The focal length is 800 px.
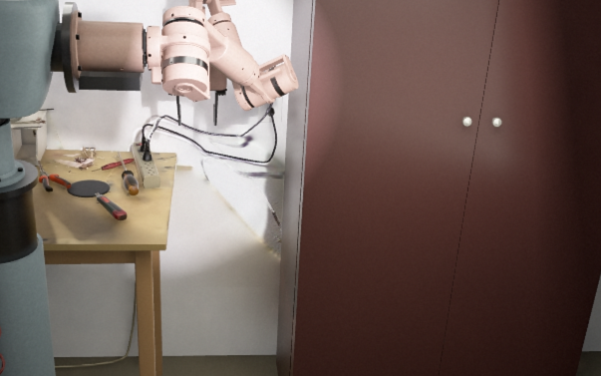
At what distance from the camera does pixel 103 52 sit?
1516 mm

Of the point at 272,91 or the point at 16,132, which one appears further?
the point at 16,132

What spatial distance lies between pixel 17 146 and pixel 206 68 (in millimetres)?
978

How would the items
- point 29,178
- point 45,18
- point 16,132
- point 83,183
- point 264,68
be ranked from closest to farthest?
point 45,18
point 29,178
point 264,68
point 83,183
point 16,132

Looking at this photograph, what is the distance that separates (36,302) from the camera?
1.71 meters

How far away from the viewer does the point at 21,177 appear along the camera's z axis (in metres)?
1.62

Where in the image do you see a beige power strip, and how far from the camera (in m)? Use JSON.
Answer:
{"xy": [150, 167], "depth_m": 2.195}

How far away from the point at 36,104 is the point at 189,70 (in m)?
0.29

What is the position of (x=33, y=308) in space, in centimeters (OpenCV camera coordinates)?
(-56.1, 25.4, 170.8)

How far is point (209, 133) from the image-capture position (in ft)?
7.80

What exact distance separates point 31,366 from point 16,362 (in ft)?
0.12

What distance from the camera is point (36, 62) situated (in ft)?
4.84

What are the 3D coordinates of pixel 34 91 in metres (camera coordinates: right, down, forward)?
(-0.483, -0.174, 1.500)

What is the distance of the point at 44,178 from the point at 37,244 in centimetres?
46.1

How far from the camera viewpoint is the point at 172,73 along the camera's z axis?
152.1 centimetres

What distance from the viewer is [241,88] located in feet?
6.20

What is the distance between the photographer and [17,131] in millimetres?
2309

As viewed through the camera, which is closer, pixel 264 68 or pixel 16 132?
pixel 264 68
